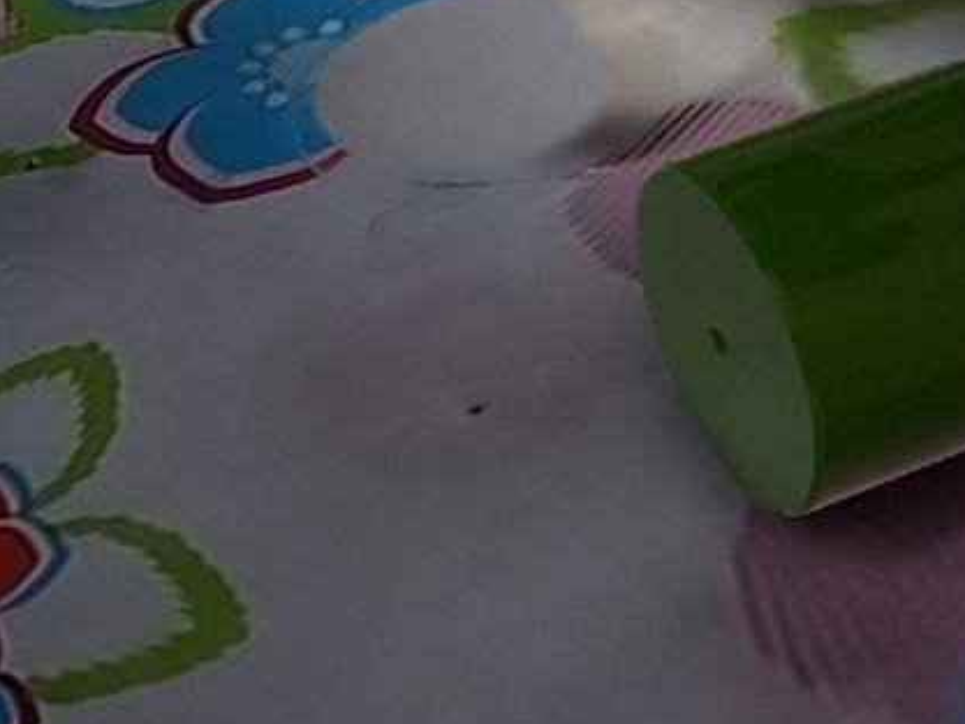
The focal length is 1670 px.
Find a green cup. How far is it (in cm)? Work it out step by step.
Pixel: (866, 264)
Edges: (815, 108), (952, 455)
Size in pixels = √((952 - 815)² + (455 - 108)²) = 373 px
Physical size ≈ 4.9 cm
Distance from the camera = focal length · physical size / size in pixels = 1670 · 4.9 / 373 = 21.9 cm
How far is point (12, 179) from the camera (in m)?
0.335
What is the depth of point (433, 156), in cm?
32.0
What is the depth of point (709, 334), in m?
0.233
